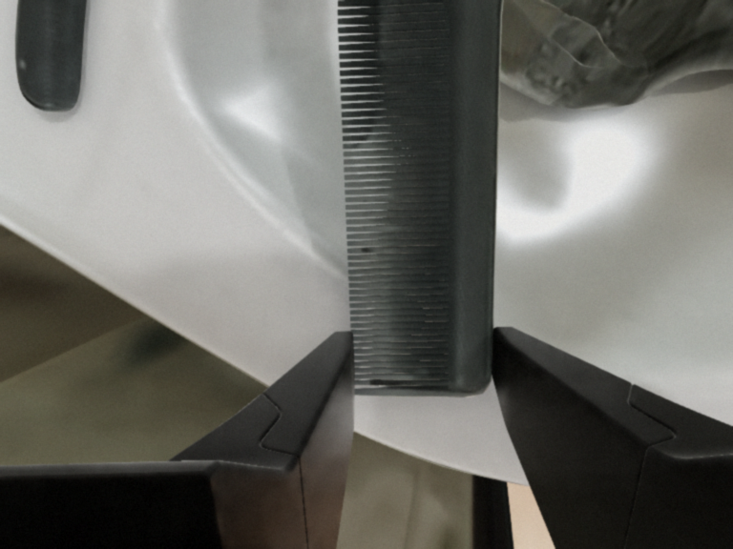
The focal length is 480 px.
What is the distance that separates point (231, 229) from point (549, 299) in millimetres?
103

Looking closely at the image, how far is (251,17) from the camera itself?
0.160 meters

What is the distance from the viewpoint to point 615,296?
15.9cm

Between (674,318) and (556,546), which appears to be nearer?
(556,546)

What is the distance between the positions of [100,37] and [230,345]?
0.089 metres

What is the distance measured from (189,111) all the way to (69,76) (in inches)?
1.18

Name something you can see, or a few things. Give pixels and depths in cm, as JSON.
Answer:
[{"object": "long black comb", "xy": [454, 272], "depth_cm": 10.1}, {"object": "long slim black utensil", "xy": [46, 80], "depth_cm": 12.3}]

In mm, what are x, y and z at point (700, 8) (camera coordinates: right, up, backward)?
(115, 92, -166)

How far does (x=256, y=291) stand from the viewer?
13.4 cm

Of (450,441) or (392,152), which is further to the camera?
(450,441)

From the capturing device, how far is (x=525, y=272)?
0.170 metres

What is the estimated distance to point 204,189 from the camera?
13.0 cm

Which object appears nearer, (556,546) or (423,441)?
(556,546)

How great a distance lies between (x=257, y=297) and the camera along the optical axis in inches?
5.31

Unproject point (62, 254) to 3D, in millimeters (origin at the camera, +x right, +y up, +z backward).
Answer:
(-91, 6, -143)

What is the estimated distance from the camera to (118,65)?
126 mm

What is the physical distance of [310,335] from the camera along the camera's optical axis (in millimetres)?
135

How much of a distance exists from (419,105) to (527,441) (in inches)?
2.63
